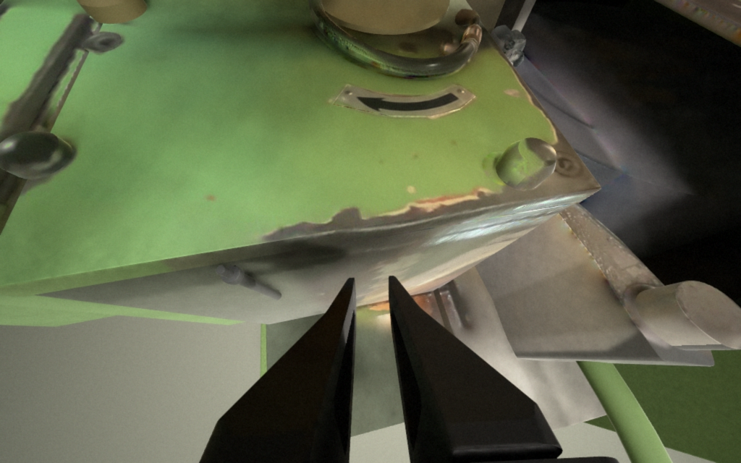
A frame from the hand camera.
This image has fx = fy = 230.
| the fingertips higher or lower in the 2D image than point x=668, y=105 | lower |
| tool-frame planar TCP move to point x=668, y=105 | right: 0.341 m; up: 0.071 m |
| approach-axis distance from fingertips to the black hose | 0.080 m |
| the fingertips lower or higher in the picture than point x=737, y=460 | higher |
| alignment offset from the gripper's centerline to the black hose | right: 0.053 m; up: 0.102 m |
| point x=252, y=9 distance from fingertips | 0.207 m |
